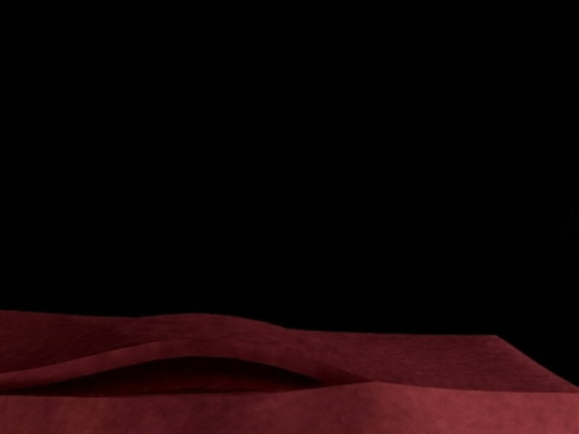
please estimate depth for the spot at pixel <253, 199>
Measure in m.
The camera is 0.23 m from the spot at pixel <253, 199>.
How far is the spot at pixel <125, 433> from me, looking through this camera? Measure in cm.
8 cm.
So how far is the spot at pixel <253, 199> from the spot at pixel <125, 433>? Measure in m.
roughly 0.16 m
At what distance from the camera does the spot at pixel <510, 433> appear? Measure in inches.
Approximately 4 in.
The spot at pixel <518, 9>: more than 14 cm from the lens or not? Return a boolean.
True
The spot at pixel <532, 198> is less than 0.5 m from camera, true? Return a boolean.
True
